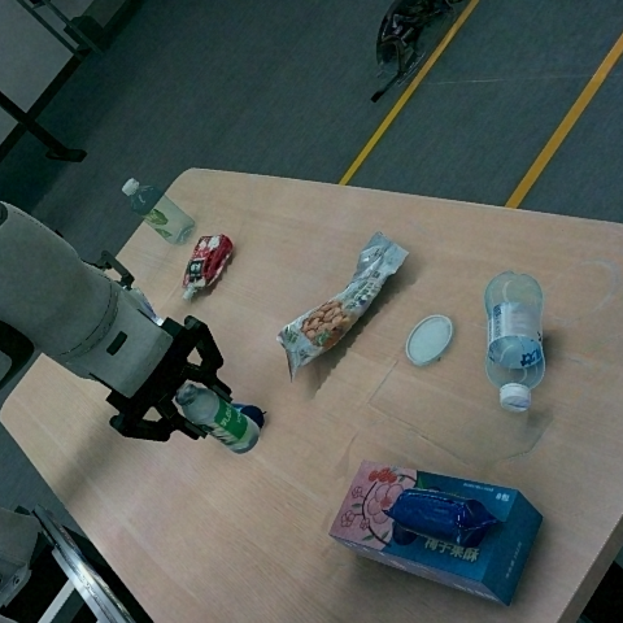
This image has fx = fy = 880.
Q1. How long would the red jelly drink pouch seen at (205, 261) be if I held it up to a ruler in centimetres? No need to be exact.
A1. ~12 centimeters

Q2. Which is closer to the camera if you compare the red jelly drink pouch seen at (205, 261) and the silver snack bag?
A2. the silver snack bag

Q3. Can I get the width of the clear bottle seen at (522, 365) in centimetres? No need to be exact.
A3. ~6 centimeters

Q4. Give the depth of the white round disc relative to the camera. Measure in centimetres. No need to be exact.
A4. ~111 centimeters

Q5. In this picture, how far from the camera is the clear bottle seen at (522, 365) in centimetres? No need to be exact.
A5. ~91 centimeters

